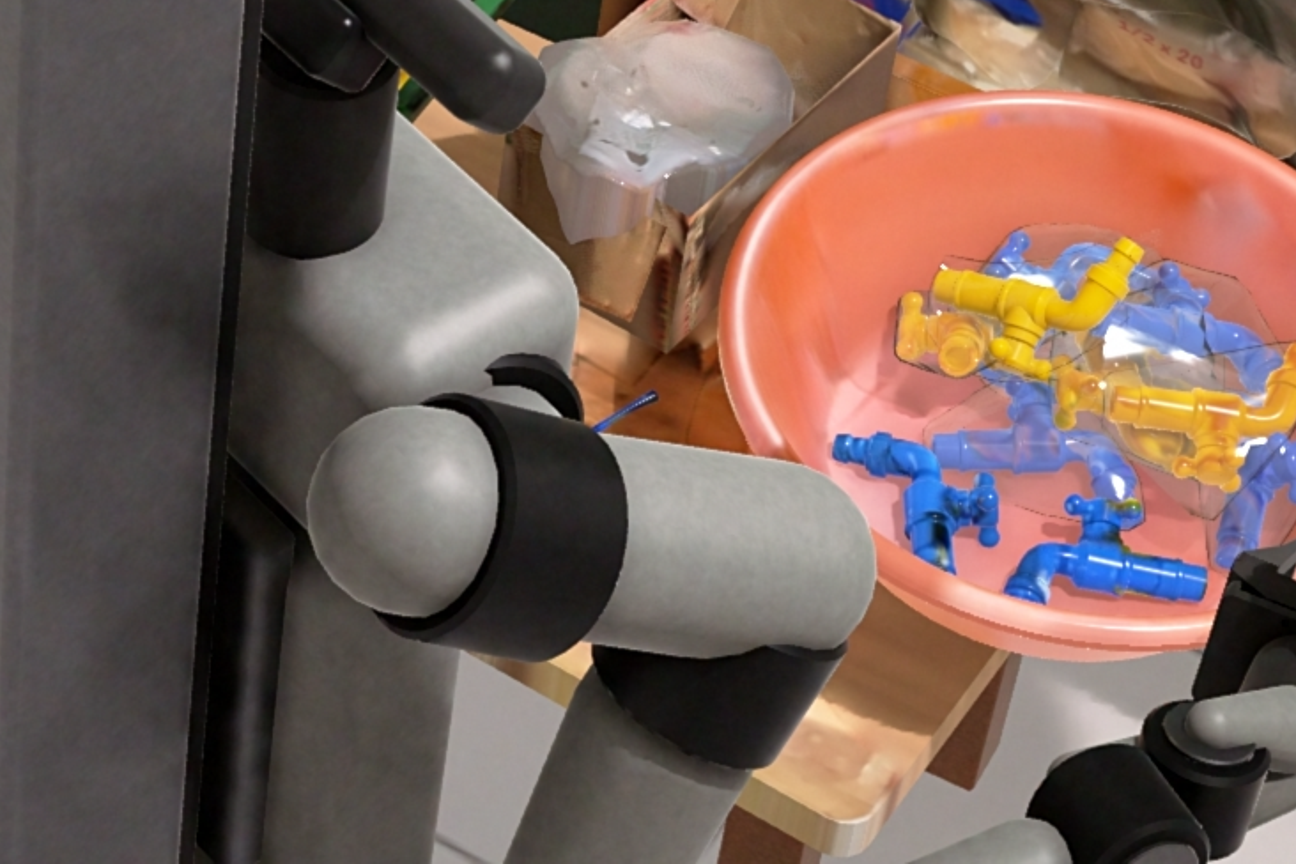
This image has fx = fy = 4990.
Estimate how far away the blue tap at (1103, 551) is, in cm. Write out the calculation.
Physical span ≈ 5.0 cm
Opposite edges: (1102, 497), (1105, 592)
Apparent span = √((1105 − 1102)² + (592 − 497)²) = 95 px
Distance = focal length × physical span / apparent span = 4990 × 5.0 / 95 = 262.6 cm
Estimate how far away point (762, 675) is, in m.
1.971
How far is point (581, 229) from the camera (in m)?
2.629
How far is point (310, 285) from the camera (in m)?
1.946
